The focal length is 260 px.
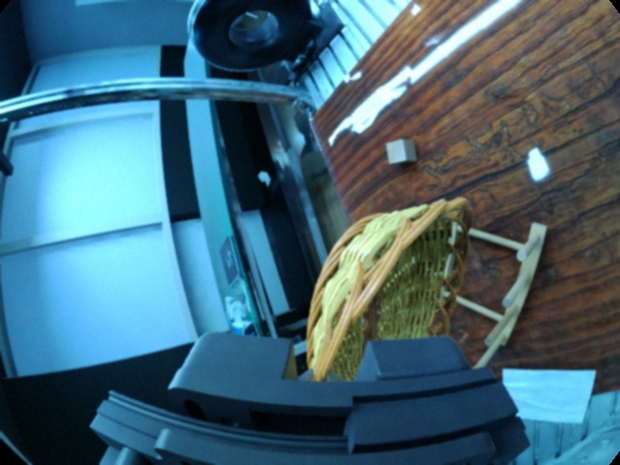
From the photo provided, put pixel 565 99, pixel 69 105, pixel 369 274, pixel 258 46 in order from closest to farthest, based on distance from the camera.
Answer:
pixel 369 274
pixel 565 99
pixel 69 105
pixel 258 46

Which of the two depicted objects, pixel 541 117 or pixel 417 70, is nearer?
pixel 541 117

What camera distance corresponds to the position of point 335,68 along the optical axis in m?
0.434

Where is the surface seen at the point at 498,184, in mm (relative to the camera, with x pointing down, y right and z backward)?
(-57, 224, -251)

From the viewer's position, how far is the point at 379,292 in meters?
0.168

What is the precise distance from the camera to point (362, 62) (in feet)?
1.239

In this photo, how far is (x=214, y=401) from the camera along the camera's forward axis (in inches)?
1.33

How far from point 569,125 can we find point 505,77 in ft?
0.307

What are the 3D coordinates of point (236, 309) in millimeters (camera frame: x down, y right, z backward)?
(378, -359, -1213)

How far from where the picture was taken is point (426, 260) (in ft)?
0.595

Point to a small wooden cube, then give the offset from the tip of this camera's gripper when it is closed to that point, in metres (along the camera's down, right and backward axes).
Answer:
[400, 148], offset (-0.201, 0.118, -0.185)

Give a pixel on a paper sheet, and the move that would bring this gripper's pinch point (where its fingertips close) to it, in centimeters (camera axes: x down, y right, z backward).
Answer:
[547, 399], offset (13.6, 31.1, -4.7)

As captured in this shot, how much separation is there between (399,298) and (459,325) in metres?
0.211

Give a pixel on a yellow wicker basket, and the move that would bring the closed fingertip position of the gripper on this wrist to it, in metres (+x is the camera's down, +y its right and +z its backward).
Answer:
(354,289), offset (-0.064, 0.012, 0.043)

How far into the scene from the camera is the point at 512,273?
0.248 meters

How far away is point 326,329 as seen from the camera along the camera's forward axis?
112 mm

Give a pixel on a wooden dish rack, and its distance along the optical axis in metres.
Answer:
(504, 325), 0.203 metres

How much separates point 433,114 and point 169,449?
1.269 ft

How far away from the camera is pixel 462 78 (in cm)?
25.3

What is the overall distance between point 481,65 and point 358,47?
0.754 feet

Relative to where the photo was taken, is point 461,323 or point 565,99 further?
point 461,323
